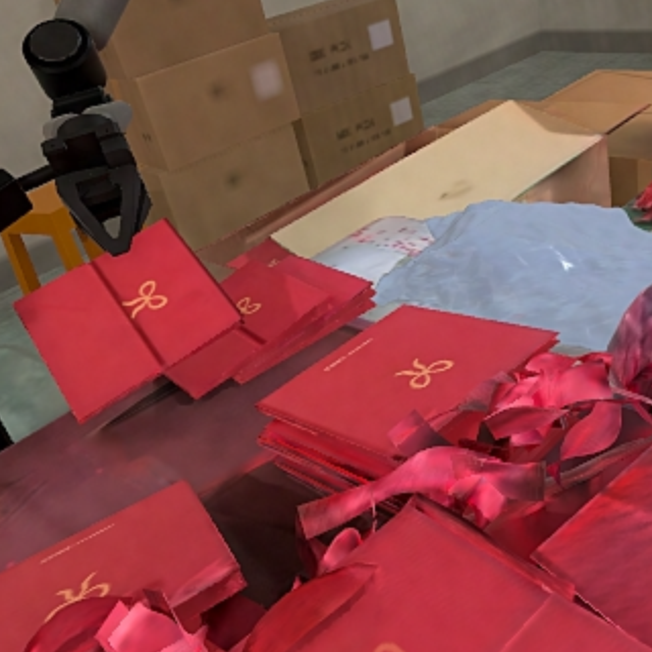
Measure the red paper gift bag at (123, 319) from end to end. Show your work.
Real span ≈ 14.1 cm
Edges: (44, 364), (209, 271)
Span in pixels = √((209 − 44)² + (364 − 271)²) = 189 px
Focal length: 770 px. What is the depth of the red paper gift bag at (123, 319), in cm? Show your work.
Depth = focal length × real span / span in pixels = 770 × 14.1 / 189 = 57.4 cm
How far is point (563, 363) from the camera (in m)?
0.41
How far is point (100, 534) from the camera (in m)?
0.45
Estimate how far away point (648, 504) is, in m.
0.31
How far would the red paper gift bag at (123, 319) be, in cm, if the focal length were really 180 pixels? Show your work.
Depth = focal length × real span / span in pixels = 180 × 14.1 / 189 = 13.4 cm
